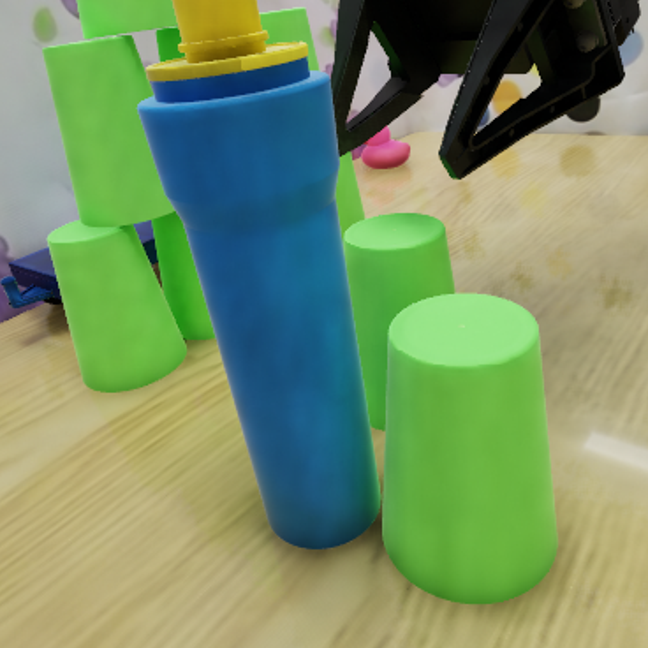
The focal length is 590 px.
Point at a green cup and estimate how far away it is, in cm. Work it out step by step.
Position in the image: (124, 289)
Edges: (98, 227), (140, 387)
Apparent size = √((140 - 98)² + (387 - 227)²) = 165 px
Real size ≈ 8.8 cm
Depth = focal length · real size / apparent size = 590 · 8.8 / 165 = 31.5 cm
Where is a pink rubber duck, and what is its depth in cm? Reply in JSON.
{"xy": [377, 154], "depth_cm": 63.9}
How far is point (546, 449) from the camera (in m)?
0.18
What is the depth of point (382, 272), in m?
0.23
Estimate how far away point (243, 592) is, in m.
0.20
